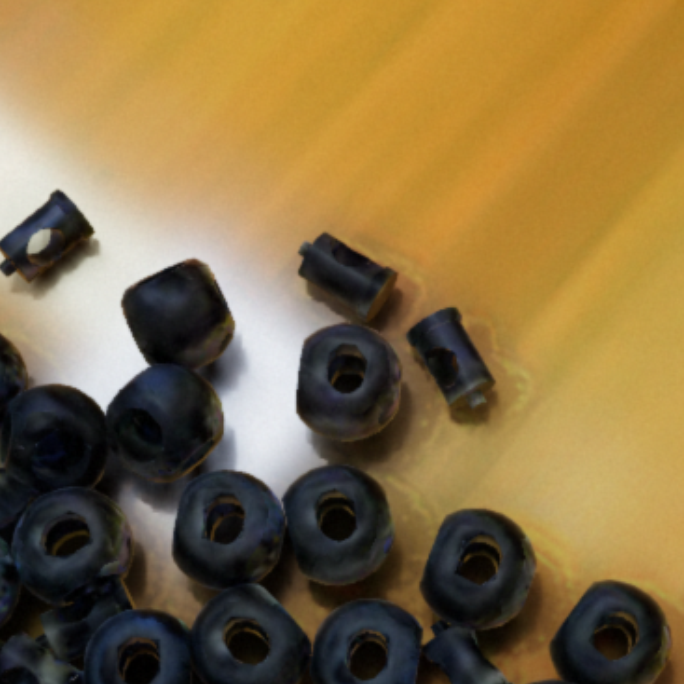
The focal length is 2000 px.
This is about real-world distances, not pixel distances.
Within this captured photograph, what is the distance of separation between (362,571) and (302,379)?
0.030m

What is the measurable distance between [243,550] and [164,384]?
0.090 ft

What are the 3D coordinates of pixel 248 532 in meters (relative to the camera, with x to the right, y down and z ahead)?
(-0.014, 0.028, 0.295)

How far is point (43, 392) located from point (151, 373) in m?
0.017

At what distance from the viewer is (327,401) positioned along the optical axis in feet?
0.987

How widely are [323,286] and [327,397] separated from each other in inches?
0.91

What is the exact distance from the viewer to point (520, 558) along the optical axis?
0.964 ft

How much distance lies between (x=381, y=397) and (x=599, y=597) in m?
0.044

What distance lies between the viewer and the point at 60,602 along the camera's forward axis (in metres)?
0.300

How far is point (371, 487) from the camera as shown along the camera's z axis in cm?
29.8

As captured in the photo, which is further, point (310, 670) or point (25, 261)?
point (25, 261)

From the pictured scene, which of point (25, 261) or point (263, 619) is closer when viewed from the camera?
point (263, 619)

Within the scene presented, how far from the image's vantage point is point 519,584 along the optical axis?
0.293 metres

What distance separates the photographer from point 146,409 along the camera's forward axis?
0.299 meters

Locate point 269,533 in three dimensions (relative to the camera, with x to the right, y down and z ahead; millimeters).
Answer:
(-11, 28, 297)

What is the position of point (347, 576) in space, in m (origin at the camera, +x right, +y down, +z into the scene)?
(0.001, 0.035, 0.297)

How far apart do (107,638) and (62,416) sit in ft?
0.111

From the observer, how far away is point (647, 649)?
0.947 feet

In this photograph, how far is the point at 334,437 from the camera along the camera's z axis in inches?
12.06

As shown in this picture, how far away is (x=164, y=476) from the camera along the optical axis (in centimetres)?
30.3
